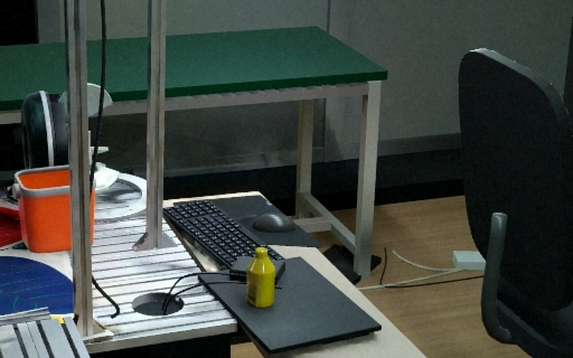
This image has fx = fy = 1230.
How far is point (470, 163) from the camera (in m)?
2.963
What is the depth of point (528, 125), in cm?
263.9
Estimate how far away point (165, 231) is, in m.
2.723
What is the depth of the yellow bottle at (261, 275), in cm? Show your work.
True size: about 11.9 cm
Edge pixels: (261, 247), (261, 308)
Size in the image = 308 - 247 = 61 px
Distance from the camera = focal length * true size / size in the image = 1230 * 11.9 / 61 = 240.0 cm
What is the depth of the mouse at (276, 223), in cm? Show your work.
True size: about 9.5 cm
Edge pixels: (252, 223), (295, 223)
Size in the image = 295 - 252 = 43 px
Distance from the camera = focal length * true size / size in the image = 1230 * 9.5 / 43 = 271.7 cm
